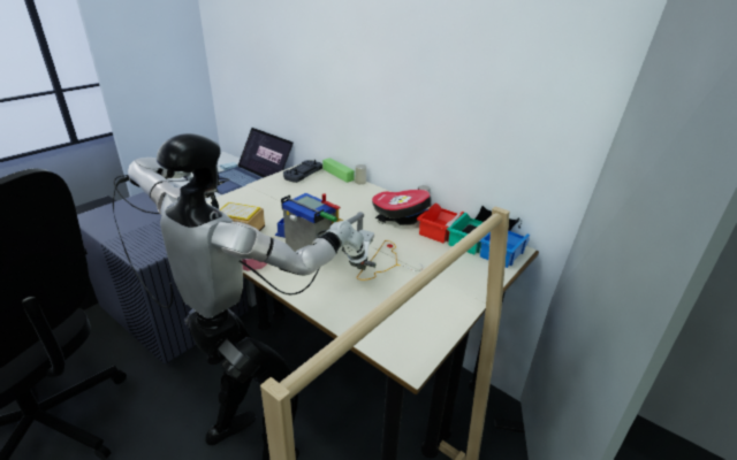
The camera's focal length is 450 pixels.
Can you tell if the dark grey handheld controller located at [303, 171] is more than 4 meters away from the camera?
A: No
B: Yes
A: No
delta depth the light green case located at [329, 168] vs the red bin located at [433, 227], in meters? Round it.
0.5 meters
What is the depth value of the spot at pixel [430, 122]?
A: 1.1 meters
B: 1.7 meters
B: 1.7 meters
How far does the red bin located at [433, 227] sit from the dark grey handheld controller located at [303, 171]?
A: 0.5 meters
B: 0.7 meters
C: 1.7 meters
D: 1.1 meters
B: 0.7 meters
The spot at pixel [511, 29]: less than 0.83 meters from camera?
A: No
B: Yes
A: No
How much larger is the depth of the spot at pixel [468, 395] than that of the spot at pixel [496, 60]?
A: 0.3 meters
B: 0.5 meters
B: 0.5 meters
